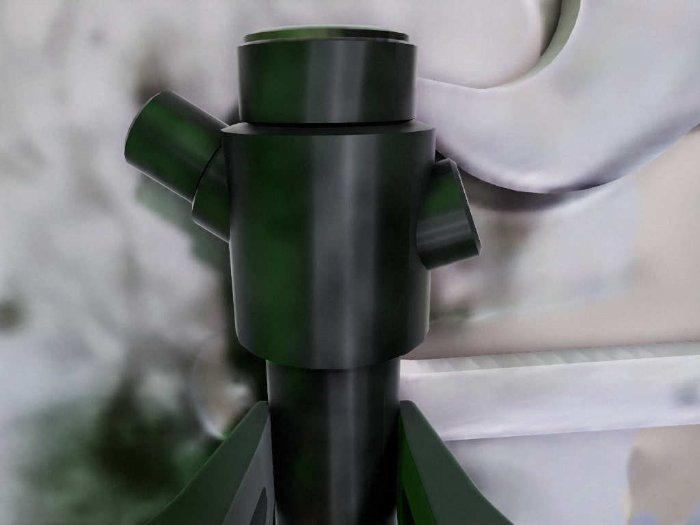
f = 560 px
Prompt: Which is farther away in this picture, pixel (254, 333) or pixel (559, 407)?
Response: pixel (559, 407)

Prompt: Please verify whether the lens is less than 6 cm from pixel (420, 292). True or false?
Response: false

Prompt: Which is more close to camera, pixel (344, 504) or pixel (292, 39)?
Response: pixel (292, 39)

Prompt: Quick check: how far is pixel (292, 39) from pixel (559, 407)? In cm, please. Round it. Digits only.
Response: 9

